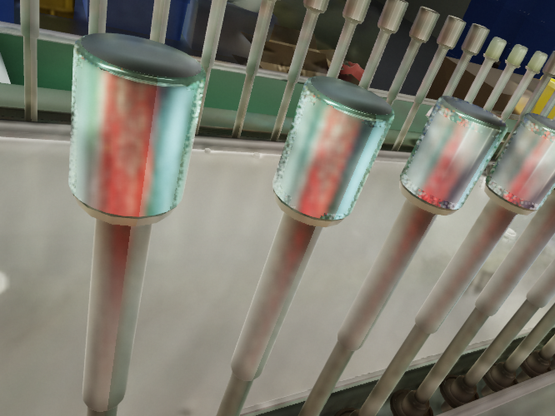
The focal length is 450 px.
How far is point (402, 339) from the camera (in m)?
0.357
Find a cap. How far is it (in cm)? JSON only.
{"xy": [454, 168], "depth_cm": 14.9}
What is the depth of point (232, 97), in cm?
83.6
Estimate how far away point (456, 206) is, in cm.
15.9
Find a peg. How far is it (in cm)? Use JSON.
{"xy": [107, 324], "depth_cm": 12.4}
